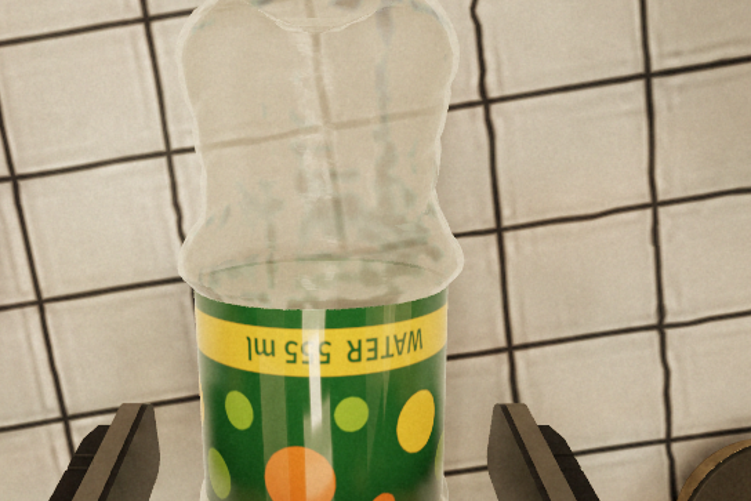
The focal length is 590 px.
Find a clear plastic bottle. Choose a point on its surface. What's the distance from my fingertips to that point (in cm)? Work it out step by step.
Where the fingertips would meet: pixel (323, 417), depth ≈ 15.6 cm
Clear plastic bottle: pixel (356, 75), depth ≈ 10.9 cm
Forward = object depth − fingertip depth = 10.9 − 15.6 = -4.7 cm
Right of the fingertips ≈ 0.6 cm
Down from the fingertips ≈ -7.5 cm
Distance = √(forward² + right² + down²) = √((-4.7)² + 0.6² + (-7.5)²) = 8.9 cm
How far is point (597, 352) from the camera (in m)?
0.186
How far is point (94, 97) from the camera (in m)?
0.174
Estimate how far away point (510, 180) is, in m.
0.177
